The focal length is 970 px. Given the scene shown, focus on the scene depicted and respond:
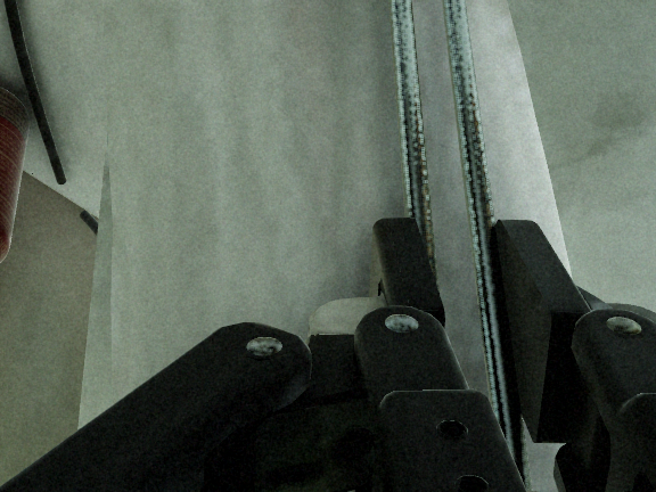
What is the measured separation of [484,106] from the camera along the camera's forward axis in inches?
8.38

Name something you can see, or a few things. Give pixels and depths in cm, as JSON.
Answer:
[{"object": "black power cord", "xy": [14, 19], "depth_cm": 55.2}]

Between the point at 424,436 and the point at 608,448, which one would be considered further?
the point at 608,448

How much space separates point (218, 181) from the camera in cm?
19.2

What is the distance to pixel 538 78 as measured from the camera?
39.4 cm

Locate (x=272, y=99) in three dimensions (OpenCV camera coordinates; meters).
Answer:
(-0.011, -0.029, 0.196)

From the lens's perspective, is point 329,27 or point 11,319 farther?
point 11,319

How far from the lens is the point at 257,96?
19.7 cm

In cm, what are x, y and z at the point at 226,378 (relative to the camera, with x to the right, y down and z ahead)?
(-1.2, 1.6, 11.4)

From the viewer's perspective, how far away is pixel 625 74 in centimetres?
37.0

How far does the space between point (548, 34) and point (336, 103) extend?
0.231m

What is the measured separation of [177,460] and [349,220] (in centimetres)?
8.9

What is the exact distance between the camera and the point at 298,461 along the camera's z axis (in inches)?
4.87

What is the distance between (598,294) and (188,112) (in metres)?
0.185

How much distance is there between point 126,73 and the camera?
220 millimetres

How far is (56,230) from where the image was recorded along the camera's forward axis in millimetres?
695

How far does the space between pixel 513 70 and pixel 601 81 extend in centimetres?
15.7

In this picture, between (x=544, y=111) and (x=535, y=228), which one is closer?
(x=535, y=228)
